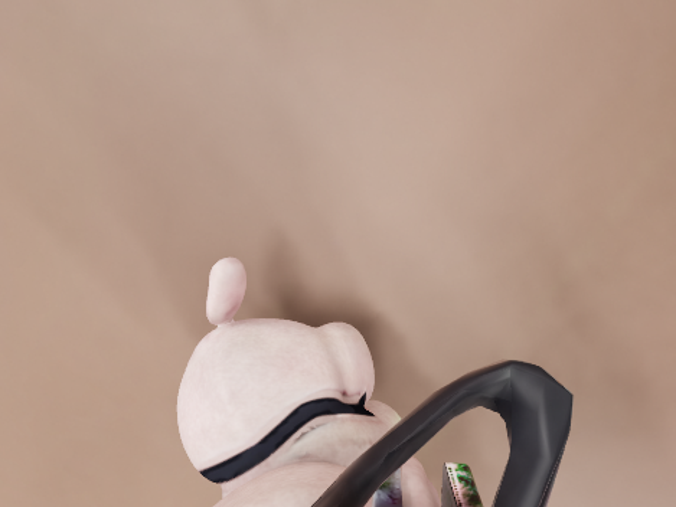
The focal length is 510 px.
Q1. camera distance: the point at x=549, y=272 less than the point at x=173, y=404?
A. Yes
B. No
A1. A. Yes

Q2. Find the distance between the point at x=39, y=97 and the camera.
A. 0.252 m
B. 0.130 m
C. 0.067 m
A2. A. 0.252 m

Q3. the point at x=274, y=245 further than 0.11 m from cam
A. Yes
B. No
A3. A. Yes

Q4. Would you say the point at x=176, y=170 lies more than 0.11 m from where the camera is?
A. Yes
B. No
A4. A. Yes

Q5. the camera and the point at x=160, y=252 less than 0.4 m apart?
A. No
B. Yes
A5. B. Yes

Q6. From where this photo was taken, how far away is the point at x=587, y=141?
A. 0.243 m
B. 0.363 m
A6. A. 0.243 m

